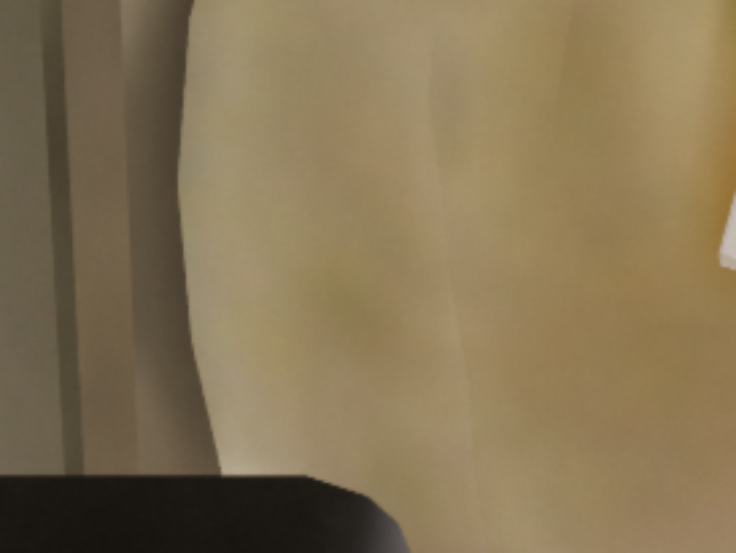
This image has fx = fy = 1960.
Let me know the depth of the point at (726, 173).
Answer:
10.5 cm.
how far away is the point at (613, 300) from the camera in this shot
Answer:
10.5 cm.
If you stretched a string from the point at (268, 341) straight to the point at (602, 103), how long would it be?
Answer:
2.6 cm.
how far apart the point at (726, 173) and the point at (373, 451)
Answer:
2.6 cm.
